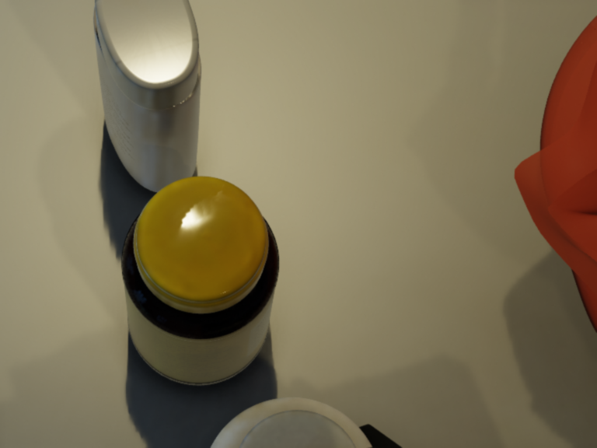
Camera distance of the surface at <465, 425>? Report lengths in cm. 75.8
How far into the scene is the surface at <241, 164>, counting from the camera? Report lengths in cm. 77.9
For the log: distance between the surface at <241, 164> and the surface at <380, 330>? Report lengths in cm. 7.8
